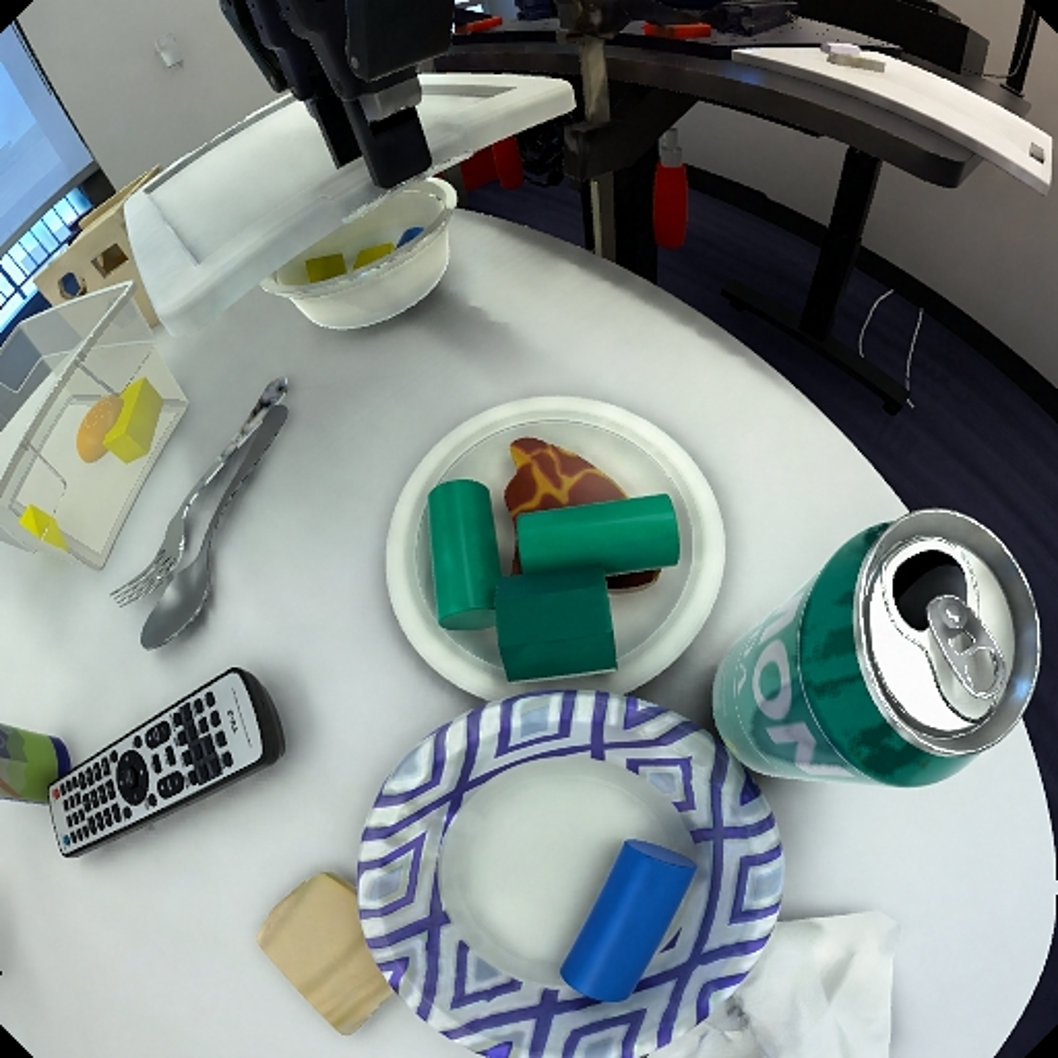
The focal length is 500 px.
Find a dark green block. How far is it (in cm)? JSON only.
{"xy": [530, 620], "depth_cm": 17.0}
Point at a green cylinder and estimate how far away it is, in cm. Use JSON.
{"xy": [616, 530], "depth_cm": 18.3}
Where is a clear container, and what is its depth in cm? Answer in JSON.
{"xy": [114, 424], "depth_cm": 25.5}
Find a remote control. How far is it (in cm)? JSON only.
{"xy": [147, 761], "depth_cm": 18.4}
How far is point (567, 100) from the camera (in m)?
0.161
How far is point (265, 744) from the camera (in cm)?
18.3
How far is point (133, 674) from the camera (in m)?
0.231
